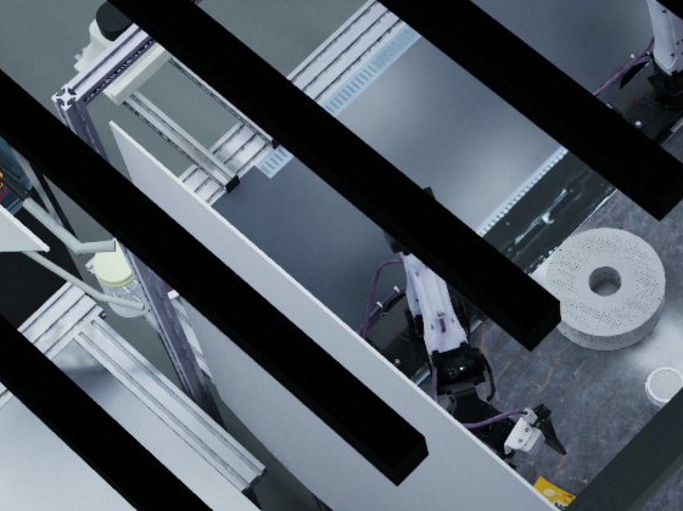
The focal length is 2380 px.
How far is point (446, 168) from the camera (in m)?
4.202
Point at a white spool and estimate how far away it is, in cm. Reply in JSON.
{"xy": [619, 271], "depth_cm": 401.0}
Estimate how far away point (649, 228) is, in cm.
410.7
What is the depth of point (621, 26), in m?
4.268
